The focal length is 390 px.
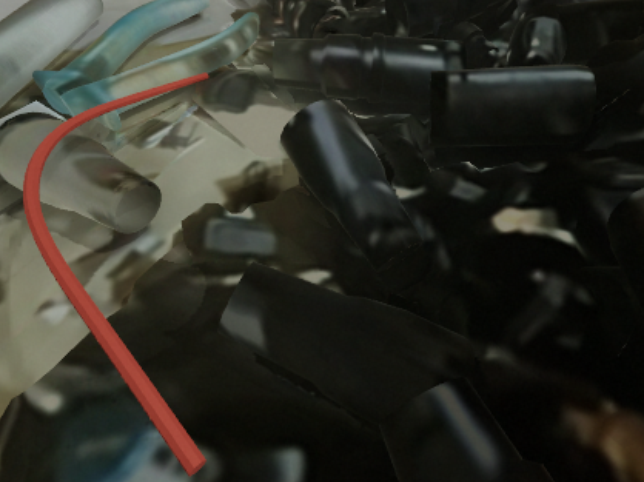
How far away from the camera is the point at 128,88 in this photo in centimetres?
14.3

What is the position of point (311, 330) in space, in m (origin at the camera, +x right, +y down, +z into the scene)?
(-0.001, 0.017, 0.077)

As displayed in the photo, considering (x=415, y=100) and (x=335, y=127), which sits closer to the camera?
(x=335, y=127)

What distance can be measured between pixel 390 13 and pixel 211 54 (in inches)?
3.06

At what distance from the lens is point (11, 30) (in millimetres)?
152

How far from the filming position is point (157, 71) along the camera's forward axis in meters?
0.15

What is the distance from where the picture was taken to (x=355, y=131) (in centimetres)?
10.2

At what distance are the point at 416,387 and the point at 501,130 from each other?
0.08 m

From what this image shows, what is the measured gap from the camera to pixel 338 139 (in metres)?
0.10

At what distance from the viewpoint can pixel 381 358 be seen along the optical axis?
75mm

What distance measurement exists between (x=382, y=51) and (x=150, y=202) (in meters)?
0.10

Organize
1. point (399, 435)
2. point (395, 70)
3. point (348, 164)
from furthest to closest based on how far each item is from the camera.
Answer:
point (395, 70) > point (348, 164) > point (399, 435)

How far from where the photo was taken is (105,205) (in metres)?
0.11

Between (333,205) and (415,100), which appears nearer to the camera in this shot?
(333,205)

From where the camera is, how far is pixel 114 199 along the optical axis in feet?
0.35

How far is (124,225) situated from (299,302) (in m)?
0.07

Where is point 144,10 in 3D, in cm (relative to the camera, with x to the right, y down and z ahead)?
(-7.7, -10.2, 17.2)

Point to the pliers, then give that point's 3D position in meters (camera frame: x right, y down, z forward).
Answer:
(65, 83), at (-0.089, -0.056, 0.142)
